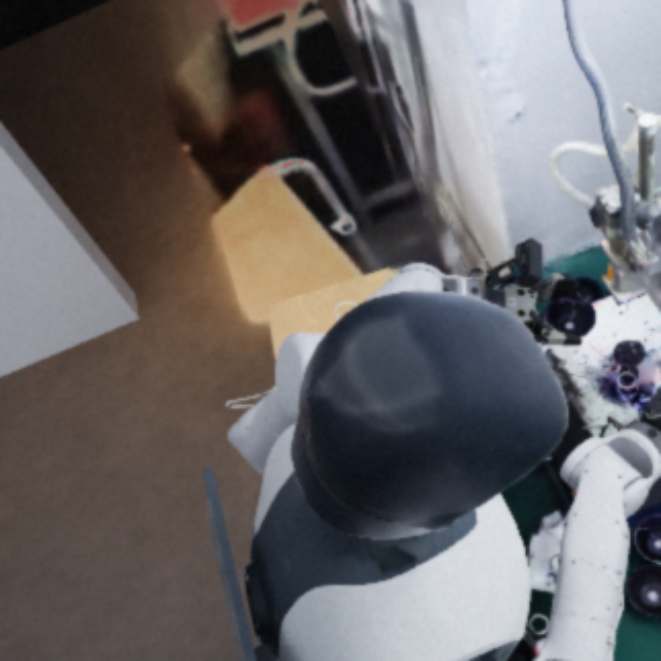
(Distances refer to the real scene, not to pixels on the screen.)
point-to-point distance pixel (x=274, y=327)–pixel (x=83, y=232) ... 0.92 metres
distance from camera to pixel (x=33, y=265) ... 2.64 metres
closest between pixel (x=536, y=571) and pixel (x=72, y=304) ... pixel (x=536, y=571)
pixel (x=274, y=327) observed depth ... 2.13 metres
